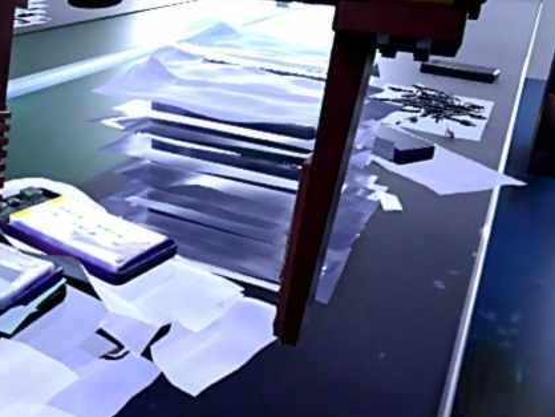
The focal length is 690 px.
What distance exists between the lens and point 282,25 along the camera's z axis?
6.437 feet

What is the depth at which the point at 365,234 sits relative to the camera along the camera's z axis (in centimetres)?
68.6

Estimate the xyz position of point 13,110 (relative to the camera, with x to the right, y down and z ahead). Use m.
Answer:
(-0.391, -0.145, 0.964)

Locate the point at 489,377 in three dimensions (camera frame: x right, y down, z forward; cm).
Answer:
(49.1, 40.3, 177.1)

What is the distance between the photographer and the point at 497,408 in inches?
65.56

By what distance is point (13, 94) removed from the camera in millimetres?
1031

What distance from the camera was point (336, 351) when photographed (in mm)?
497

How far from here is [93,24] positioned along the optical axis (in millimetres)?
1734

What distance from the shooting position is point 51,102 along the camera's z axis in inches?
40.25

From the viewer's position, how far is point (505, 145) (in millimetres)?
1022

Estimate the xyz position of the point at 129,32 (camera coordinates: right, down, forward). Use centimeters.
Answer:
(-37.1, -44.0, 166.5)

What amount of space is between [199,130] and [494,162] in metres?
0.518

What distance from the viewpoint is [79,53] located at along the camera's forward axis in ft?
4.525

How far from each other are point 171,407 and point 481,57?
1.443m
